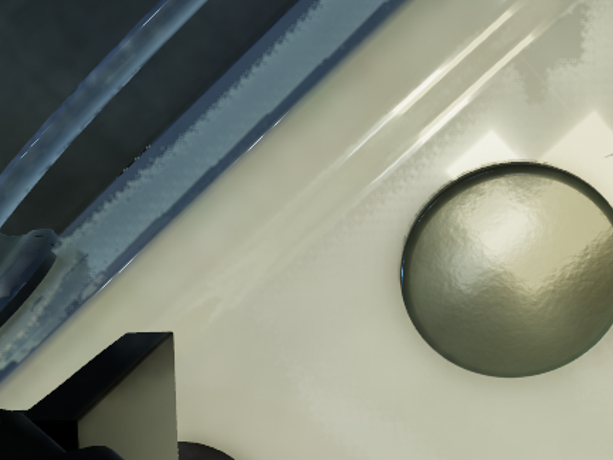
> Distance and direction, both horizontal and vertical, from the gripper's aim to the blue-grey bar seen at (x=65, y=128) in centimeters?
Just 17 cm to the left and 3 cm up.
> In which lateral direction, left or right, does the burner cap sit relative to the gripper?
The answer is right.
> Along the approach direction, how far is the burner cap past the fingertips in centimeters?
10 cm ahead.
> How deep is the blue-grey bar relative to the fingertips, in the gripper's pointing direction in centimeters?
Close to 25 cm.
